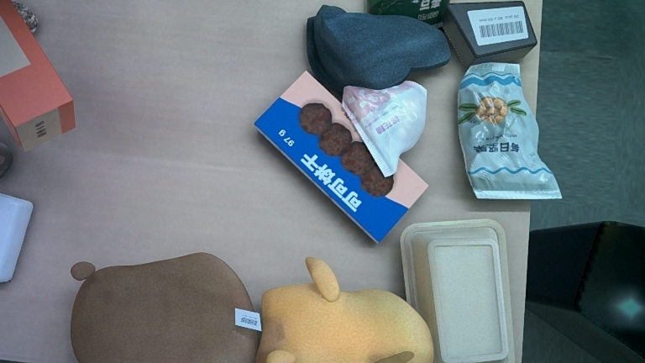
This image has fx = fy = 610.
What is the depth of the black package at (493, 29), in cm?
72.8
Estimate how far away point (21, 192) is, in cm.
77.9
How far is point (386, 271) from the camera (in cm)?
76.0
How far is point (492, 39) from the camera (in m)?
0.742
